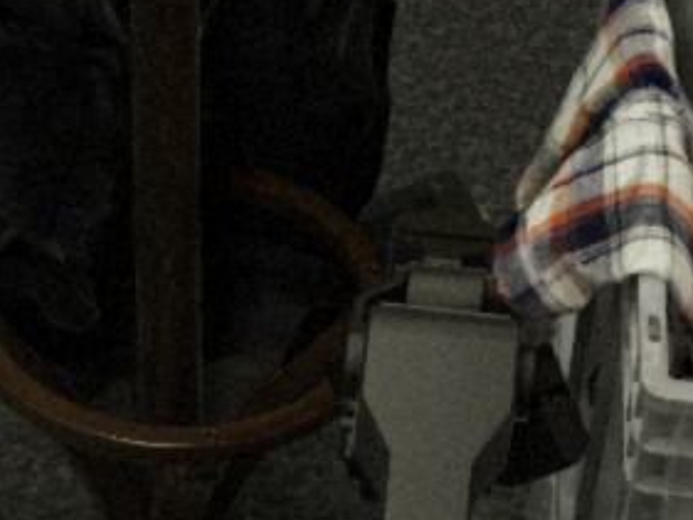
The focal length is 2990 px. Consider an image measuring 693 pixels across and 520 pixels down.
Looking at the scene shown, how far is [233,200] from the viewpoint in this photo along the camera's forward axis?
203.0cm

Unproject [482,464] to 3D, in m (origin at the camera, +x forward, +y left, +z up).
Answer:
(1.293, -0.059, -0.088)

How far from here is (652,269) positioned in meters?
1.706

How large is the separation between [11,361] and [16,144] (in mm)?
136

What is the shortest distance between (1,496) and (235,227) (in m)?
0.600

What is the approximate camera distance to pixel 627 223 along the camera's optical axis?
5.690ft

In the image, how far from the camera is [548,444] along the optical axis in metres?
1.725

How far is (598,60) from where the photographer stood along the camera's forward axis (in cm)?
189.5

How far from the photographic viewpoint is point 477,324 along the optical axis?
131.9 cm

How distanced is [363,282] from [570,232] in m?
0.225

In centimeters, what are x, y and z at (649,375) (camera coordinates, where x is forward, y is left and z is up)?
(164.6, -16.7, -6.4)

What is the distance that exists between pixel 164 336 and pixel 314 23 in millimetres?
227

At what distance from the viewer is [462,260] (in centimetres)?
158.2

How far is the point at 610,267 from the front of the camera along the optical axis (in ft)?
5.657

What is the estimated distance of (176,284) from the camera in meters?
1.890

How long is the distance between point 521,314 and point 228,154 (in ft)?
2.274

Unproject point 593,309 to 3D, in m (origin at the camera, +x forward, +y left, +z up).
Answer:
(2.112, -0.174, -0.035)
